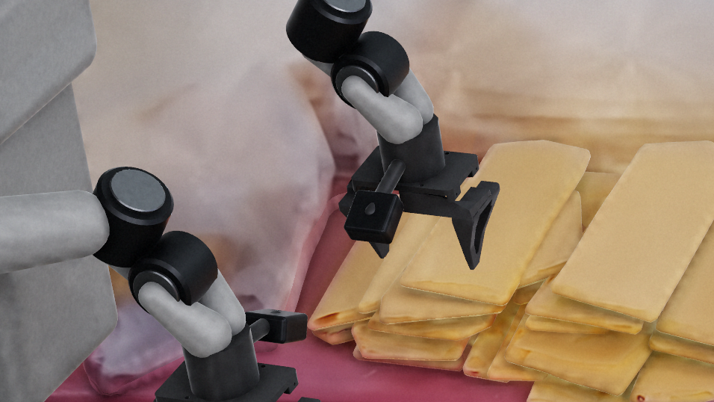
What distance is there between point <216, 373> and point <125, 56>?
1. 2 ft
2. 5 ft
3. 3 ft
Answer: 3
Find the distance between the tan packet seen at <644, 232> and the camera.
1. 39 ft
2. 10 ft
3. 20 ft
4. 79 ft
Answer: 2
Give me the range from the camera to point <340, 182>.
1. 6 ft
2. 11 ft
3. 3 ft
4. 20 ft
Answer: 2
Estimate the true distance between point <208, 159> and point <197, 264>.
1. 12 ft
2. 3 ft
3. 4 ft
4. 7 ft
Answer: 2
Check which of point <216, 373> and point <208, 159> is farther from the camera.
1. point <216, 373>
2. point <208, 159>
Answer: 2
Which is nearest the camera out of point <197, 264> and point <609, 214>?
1. point <197, 264>
2. point <609, 214>
Answer: 1
What depth does the camera see point <703, 286> at?
1. 36 ft
2. 19 ft
3. 10 ft
Answer: 3
